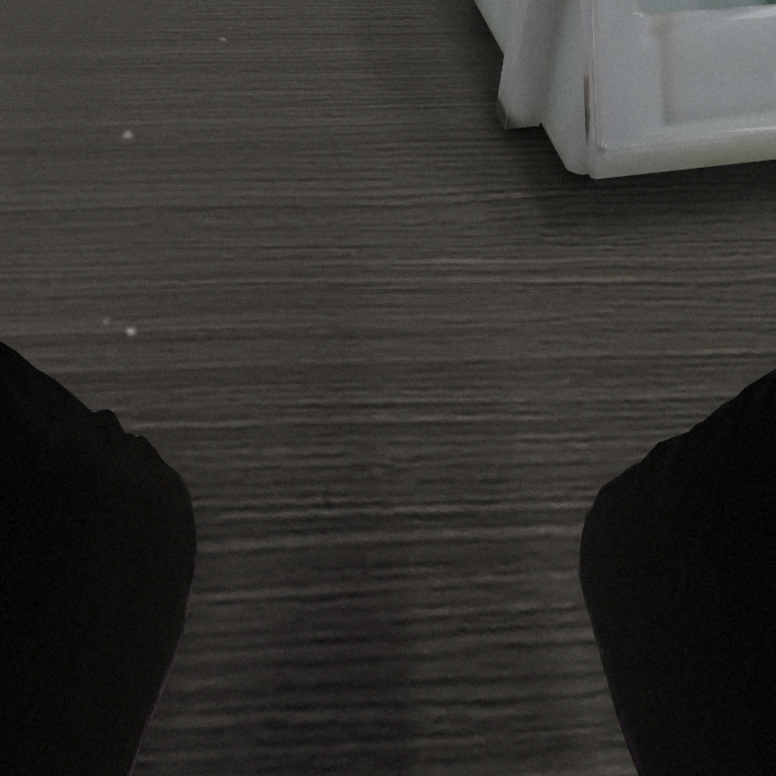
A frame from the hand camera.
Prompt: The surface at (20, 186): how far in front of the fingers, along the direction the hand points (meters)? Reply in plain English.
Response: The forward distance from the fingertips along the gripper's pointing direction to the surface at (20, 186) is 0.13 meters.

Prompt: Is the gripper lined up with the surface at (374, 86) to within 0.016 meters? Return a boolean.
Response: false

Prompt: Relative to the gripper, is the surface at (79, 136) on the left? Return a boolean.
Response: true

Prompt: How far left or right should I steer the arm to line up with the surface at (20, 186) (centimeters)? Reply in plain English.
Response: Measured left/right from the fingertips, the surface at (20, 186) sits 9 centimeters to the left.

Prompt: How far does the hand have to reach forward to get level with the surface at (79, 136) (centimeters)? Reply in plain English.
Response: The approach-axis offset between the TCP and the surface at (79, 136) is 15 centimeters.

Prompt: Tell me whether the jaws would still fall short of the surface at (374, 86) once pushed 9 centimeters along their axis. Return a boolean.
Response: true

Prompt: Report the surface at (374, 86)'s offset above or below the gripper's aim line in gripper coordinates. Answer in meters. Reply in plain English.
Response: For the arm to point straight at the surface at (374, 86), its up/down shift in the gripper's own frame is 0.03 meters up.

